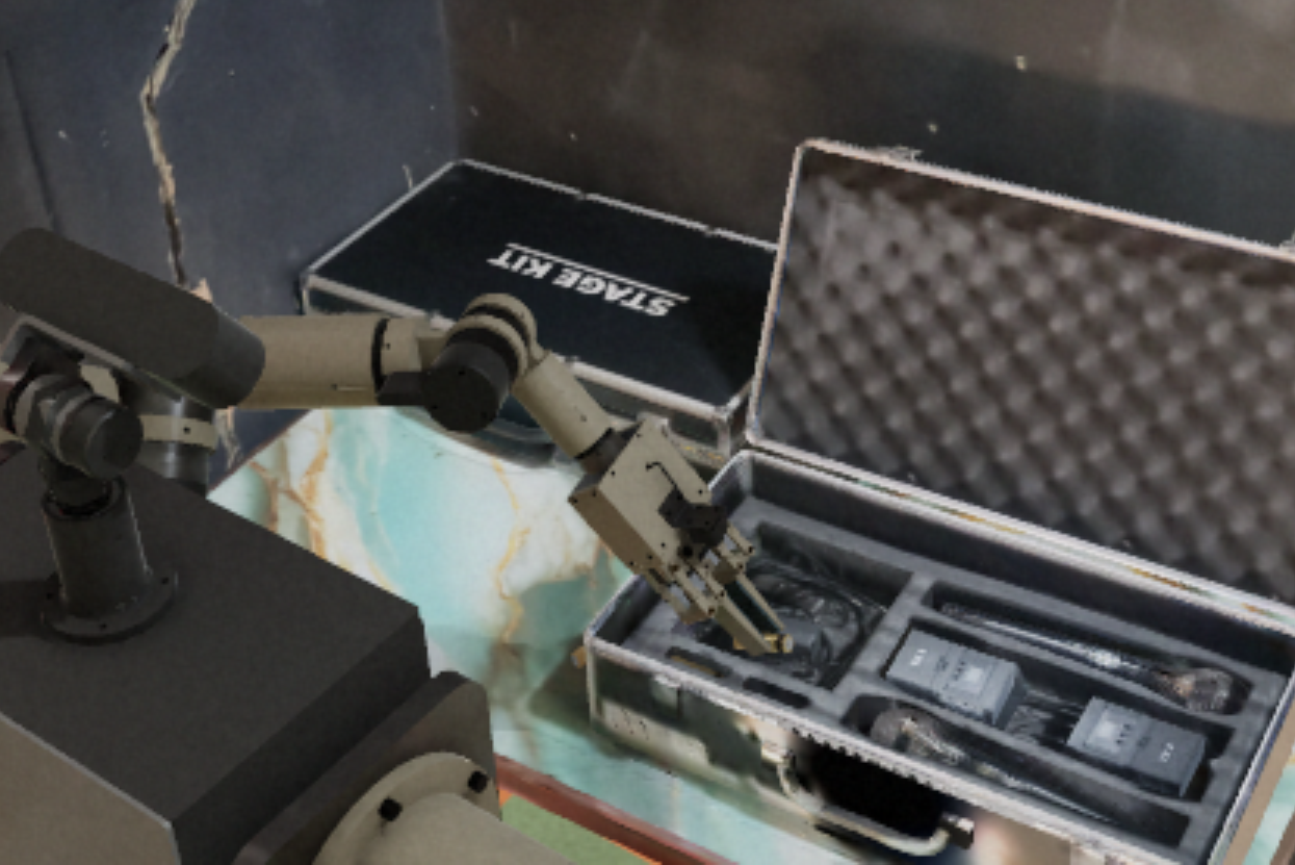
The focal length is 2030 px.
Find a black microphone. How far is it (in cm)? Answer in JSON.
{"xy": [1199, 685], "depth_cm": 157.8}
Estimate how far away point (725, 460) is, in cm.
181.4
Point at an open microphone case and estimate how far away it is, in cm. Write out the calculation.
Location: (894, 332)
Edges: (1024, 530), (1107, 206)
Apparent size = √((1107 - 1024)² + (530 - 206)²) = 334 px
Actual size ≈ 28.0 cm
Distance from the camera = focal length · actual size / apparent size = 2030 · 28.0 / 334 = 170.2 cm
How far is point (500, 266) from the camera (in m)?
2.01
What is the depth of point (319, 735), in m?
1.00
